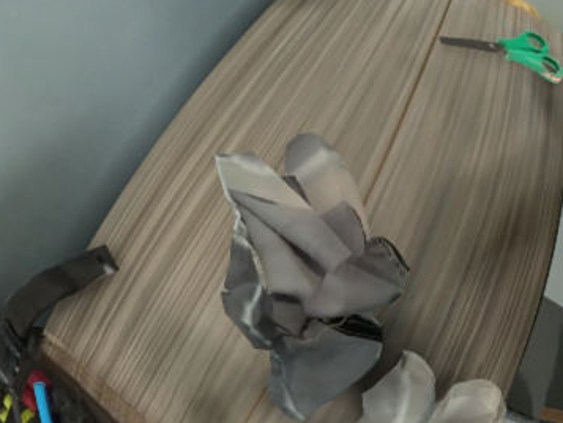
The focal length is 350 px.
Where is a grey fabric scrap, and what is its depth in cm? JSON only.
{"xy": [305, 294], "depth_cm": 14.6}
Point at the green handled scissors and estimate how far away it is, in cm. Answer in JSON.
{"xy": [538, 56], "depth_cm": 24.8}
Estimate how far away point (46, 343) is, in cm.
19.3
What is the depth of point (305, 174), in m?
0.178
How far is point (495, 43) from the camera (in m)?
0.254
